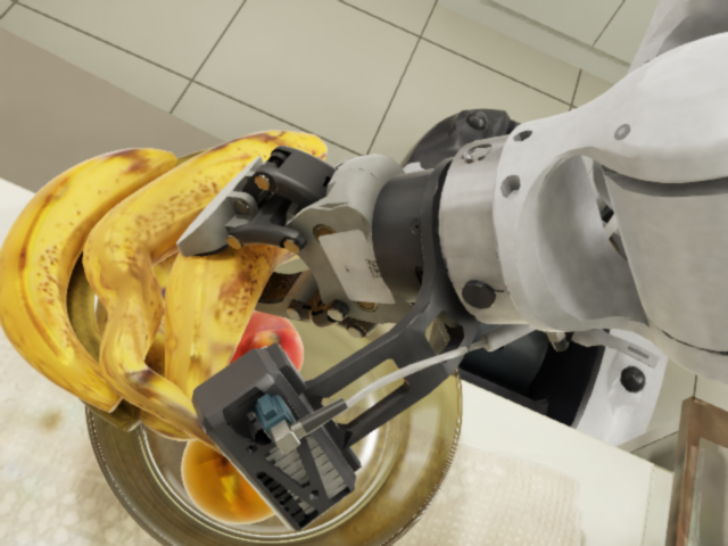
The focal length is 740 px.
Q1. Can you tell how far the surface at column 224, row 160 is from the camera? Give it in millimetres. Reply in plain English.
A1. It's roughly 420mm from the lens.

Q2. Using depth, how far is the surface at column 226, row 40 from the surface at column 716, row 91? Give it in millimetres. Reply in plain English.
A2. Approximately 1847mm.

Q3. what is distance of the surface at column 385, row 88 to the camera
Give it in millimetres. Reply in plain English.
A3. 1966mm.

